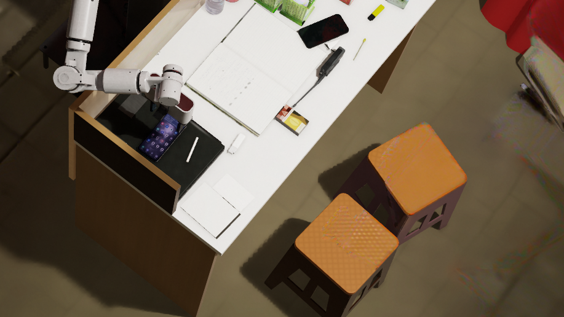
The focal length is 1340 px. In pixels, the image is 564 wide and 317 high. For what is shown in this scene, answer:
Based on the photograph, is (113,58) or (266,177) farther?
(113,58)

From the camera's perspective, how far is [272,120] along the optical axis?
425.9 centimetres

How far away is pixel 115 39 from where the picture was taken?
4856 millimetres

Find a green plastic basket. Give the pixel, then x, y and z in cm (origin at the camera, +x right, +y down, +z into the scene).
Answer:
[289,16], at (2.4, -46.8, 440.5)

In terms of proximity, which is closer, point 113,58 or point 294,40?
point 294,40

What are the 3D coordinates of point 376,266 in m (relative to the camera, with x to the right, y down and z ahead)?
(0.316, 0.362, 4.468)

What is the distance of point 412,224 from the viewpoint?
15.423ft

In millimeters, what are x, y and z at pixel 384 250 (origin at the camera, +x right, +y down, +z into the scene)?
(344, 308, 4495)

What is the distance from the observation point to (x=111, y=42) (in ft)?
15.908

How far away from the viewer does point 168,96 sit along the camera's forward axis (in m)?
3.686

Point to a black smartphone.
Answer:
(336, 28)

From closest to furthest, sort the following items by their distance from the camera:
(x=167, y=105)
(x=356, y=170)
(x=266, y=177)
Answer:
(x=167, y=105) → (x=266, y=177) → (x=356, y=170)

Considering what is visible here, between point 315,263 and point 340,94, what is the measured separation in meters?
0.571

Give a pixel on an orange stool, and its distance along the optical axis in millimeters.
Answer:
[422,176], 4619 millimeters

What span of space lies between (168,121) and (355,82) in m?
0.639

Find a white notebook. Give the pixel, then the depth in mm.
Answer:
(253, 45), 4351 mm

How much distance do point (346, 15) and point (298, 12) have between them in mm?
181

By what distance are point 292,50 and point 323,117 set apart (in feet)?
0.832

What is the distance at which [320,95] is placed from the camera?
14.184ft

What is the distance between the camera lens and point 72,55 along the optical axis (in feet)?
12.176

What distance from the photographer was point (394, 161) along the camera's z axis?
4.626 m
